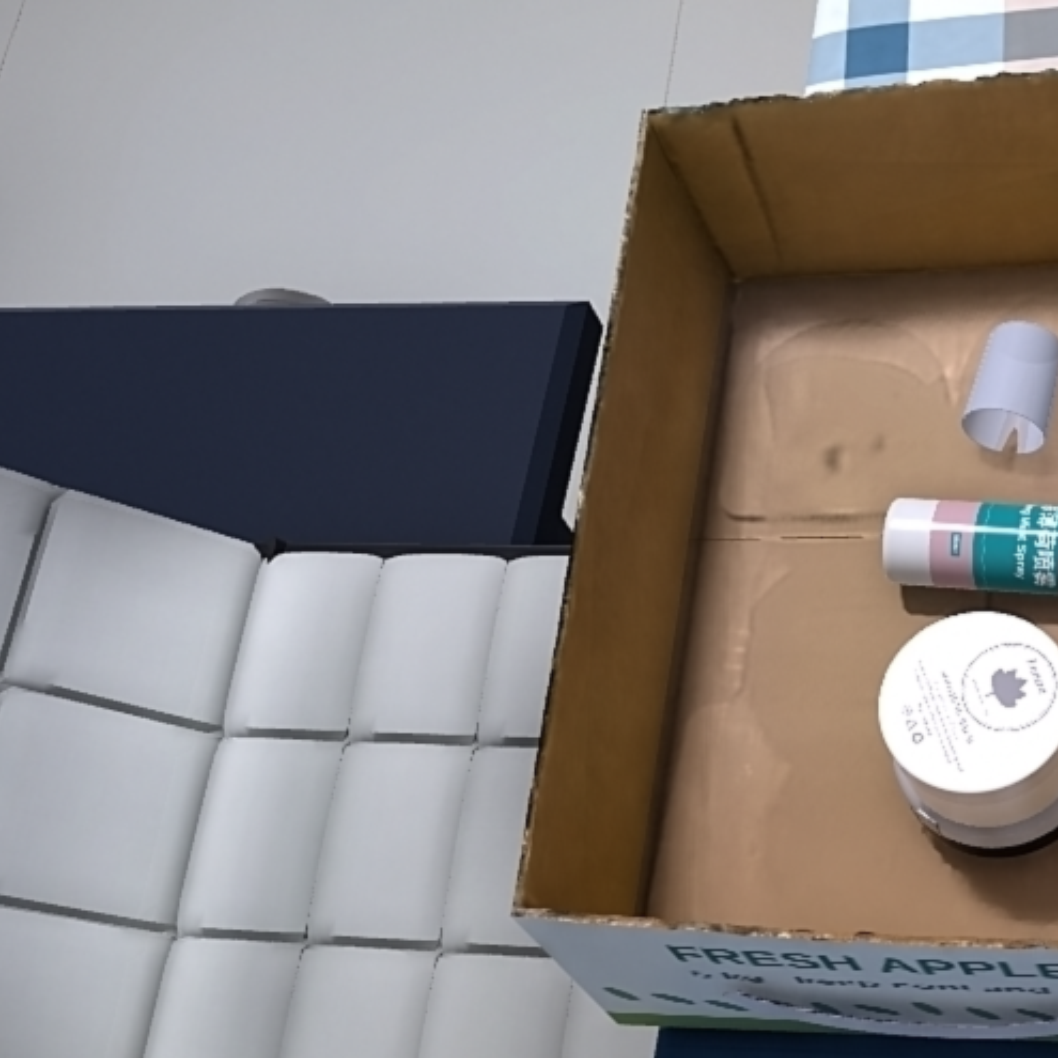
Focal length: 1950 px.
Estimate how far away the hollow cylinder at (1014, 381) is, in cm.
79.5
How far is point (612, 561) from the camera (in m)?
0.727
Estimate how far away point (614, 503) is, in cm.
73.0
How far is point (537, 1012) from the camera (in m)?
0.989
